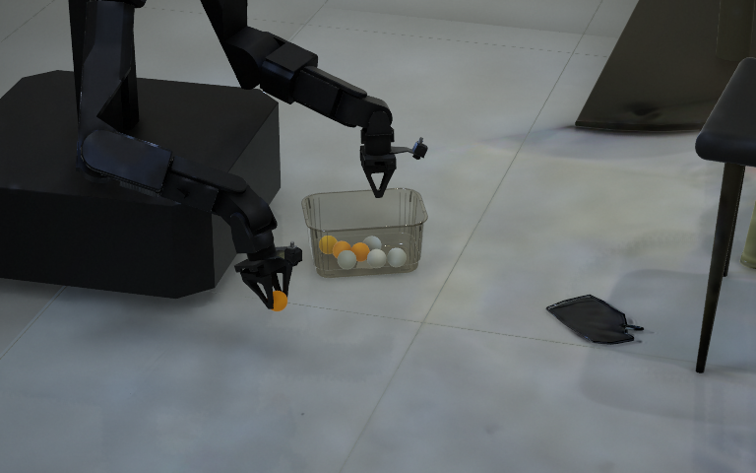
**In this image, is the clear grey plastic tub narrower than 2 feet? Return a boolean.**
true

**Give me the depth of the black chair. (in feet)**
12 feet

